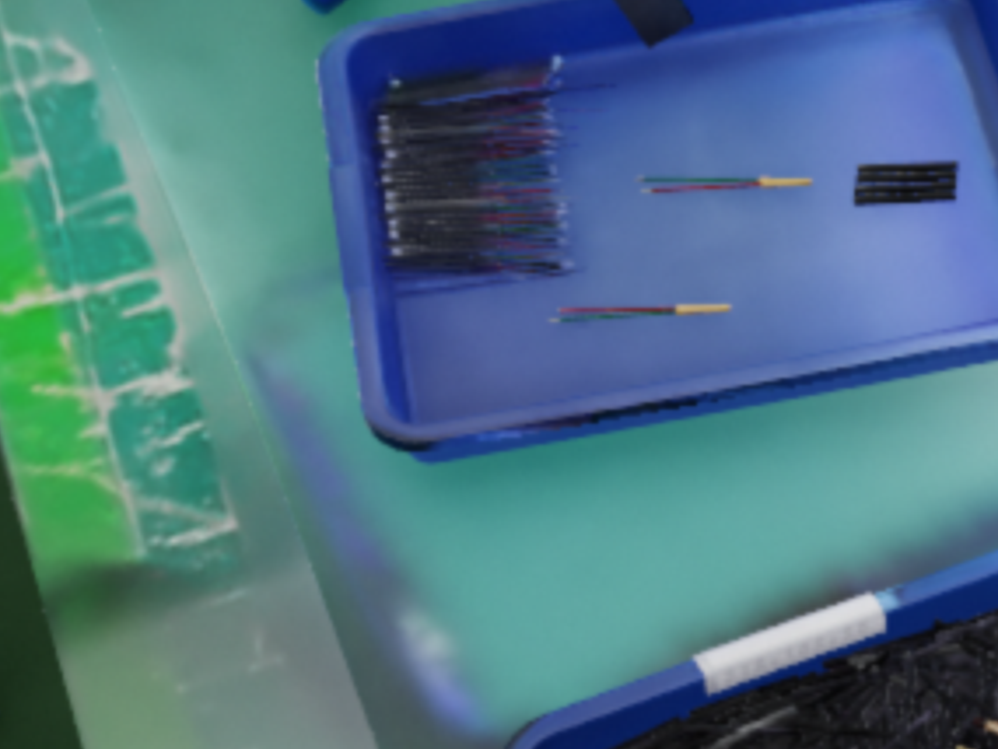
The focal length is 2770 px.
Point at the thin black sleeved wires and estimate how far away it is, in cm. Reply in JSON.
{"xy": [449, 253], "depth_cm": 82.9}
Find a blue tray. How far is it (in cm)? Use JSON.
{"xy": [964, 78], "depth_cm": 85.6}
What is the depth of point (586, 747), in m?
0.712
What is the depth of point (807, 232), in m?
0.825
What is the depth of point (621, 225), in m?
0.835
